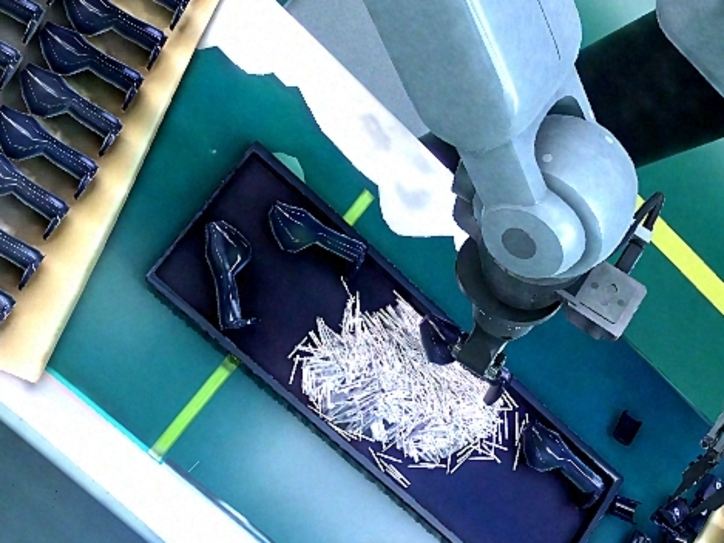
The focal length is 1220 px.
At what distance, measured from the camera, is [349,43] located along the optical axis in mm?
1695

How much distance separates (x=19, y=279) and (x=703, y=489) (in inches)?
26.15

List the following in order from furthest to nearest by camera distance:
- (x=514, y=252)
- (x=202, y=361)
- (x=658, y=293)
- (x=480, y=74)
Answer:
(x=658, y=293), (x=202, y=361), (x=514, y=252), (x=480, y=74)

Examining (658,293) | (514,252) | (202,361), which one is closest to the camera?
(514,252)

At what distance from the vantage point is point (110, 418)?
3.133 feet

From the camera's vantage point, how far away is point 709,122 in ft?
3.385

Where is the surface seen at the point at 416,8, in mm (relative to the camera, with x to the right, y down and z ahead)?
(28, -137, 634)

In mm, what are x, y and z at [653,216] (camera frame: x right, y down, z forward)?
(196, -37, 819)

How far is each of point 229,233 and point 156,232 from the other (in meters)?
0.061

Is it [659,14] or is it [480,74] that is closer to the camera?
[480,74]

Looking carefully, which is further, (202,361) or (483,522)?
(483,522)

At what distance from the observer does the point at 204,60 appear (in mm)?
1030

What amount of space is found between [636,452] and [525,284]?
0.437m

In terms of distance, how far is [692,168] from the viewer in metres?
2.229

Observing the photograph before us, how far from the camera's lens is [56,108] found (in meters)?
0.944

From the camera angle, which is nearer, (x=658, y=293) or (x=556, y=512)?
(x=556, y=512)

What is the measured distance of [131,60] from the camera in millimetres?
1000

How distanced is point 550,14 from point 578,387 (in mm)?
538

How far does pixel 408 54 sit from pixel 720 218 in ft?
5.582

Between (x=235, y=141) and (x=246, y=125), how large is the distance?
17 millimetres

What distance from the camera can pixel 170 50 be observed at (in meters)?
1.015

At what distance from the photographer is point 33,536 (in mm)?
923

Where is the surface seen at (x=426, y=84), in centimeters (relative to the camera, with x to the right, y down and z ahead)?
(3.5, -10.2, 66.5)
